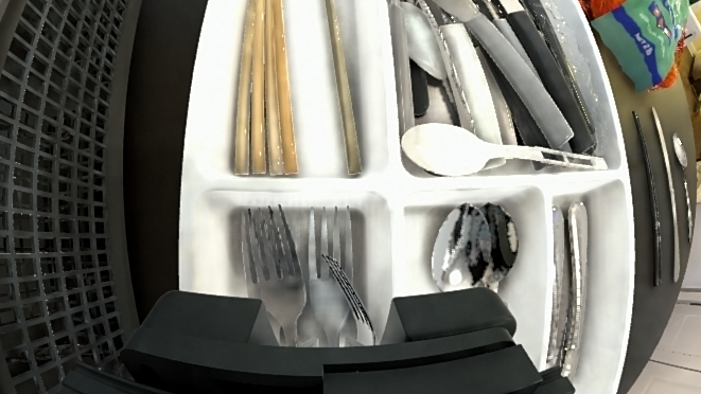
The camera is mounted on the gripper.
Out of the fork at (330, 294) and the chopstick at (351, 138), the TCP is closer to the fork.
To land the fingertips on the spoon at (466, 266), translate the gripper 8.2 centimeters to the right, 2.2 centimeters up and 3.3 centimeters forward.
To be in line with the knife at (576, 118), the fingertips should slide 17.0 centimeters to the right.
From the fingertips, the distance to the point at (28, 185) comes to 25.5 centimeters.
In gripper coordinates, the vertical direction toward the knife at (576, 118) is up.
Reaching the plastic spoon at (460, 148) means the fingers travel 7.1 centimeters to the right, 9.2 centimeters up and 4.5 centimeters forward.
